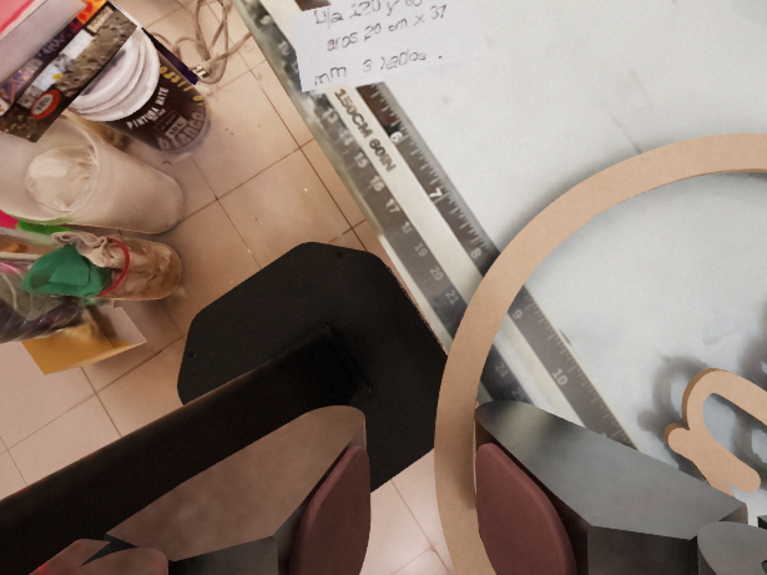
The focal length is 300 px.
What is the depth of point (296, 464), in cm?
6.6
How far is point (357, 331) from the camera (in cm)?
63.6
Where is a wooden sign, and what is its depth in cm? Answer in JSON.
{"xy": [450, 424], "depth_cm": 9.3}
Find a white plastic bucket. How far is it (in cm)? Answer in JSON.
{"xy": [29, 183], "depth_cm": 68.4}
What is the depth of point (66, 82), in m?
0.599
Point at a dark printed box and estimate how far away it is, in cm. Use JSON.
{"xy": [45, 89], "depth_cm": 59.6}
